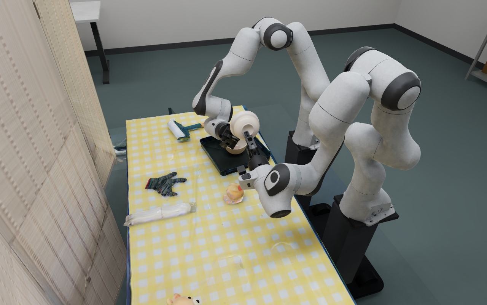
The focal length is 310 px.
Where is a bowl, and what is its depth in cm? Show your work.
Location: (242, 122)
Edge pixels: (230, 129), (259, 121)
Size in pixels = sqrt((259 - 230)^2 + (129 - 121)^2) = 30 px
Real size: about 11.5 cm
Depth = focal length * real size / size in pixels = 310 * 11.5 / 30 = 118.8 cm
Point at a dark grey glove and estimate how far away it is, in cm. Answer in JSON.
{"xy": [162, 185], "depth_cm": 137.6}
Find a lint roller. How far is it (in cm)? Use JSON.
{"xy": [179, 133], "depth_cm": 163.8}
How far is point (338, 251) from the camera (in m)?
1.376
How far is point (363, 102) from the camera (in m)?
0.804
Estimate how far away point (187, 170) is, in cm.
148.3
